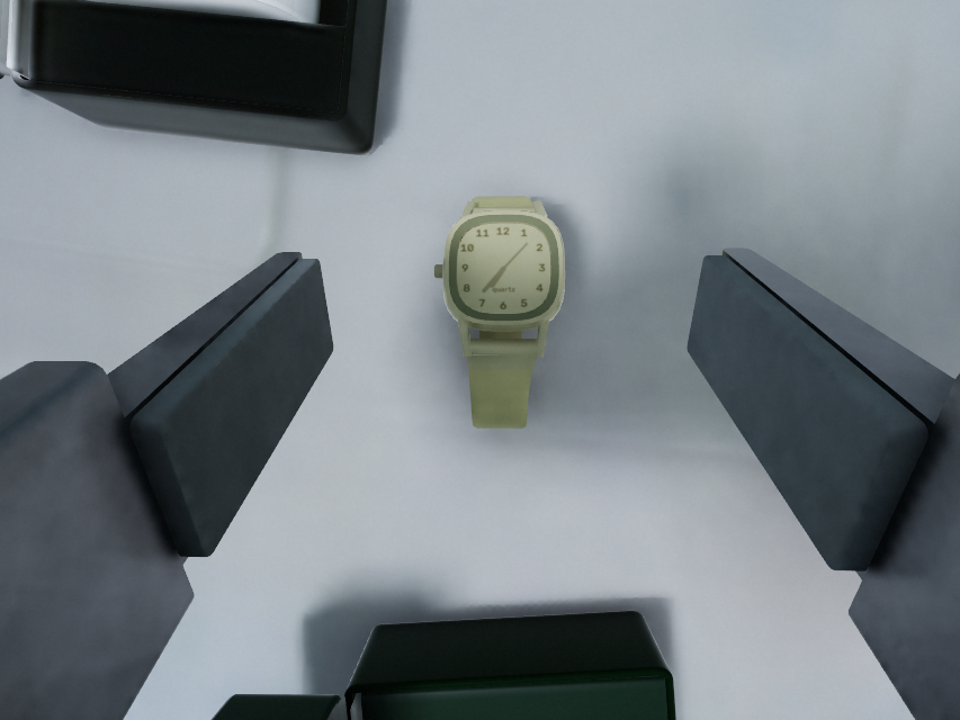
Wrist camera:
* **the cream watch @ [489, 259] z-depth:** 150 mm
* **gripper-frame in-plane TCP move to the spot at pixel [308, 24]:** left by 60 mm / up by 47 mm
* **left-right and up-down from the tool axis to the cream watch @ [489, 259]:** left by 4 mm / down by 11 mm
